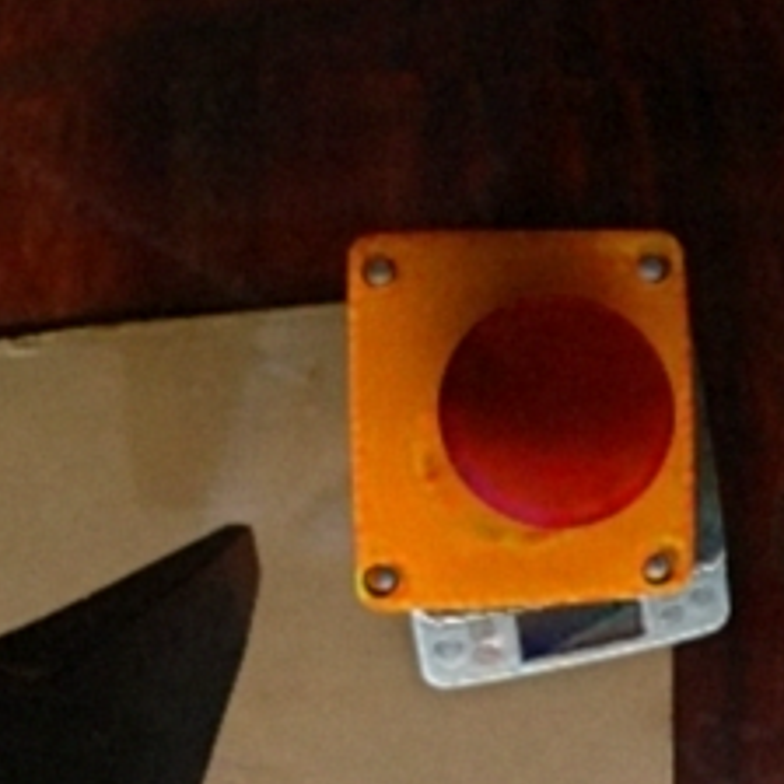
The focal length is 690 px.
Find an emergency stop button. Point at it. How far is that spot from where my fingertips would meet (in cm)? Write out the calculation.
Where the fingertips would meet: pixel (522, 546), depth ~ 10.9 cm
Emergency stop button: pixel (575, 376), depth ~ 10.4 cm
Forward = object depth - fingertip depth = 10.4 - 10.9 = -0.5 cm
Right of the fingertips ~ 0.8 cm
Down from the fingertips ~ -2.7 cm
Distance = sqrt(forward**2 + right**2 + down**2) = sqrt((-0.5)**2 + 0.8**2 + (-2.7)**2) = 2.9 cm
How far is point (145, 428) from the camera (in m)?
0.221
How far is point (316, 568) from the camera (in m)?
0.223
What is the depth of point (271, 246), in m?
0.233
